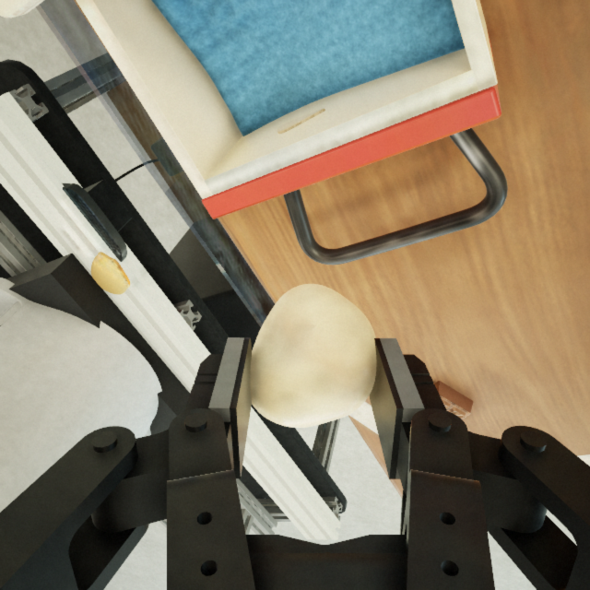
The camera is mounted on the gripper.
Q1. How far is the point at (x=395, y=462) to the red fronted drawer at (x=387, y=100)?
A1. approx. 11.0 centimetres

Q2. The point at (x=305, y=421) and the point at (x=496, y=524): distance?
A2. approx. 6.2 centimetres

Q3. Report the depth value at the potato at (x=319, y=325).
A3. approx. 13.4 centimetres

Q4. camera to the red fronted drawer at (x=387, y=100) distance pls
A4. approx. 15.5 centimetres

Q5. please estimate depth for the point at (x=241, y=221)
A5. approx. 29.9 centimetres

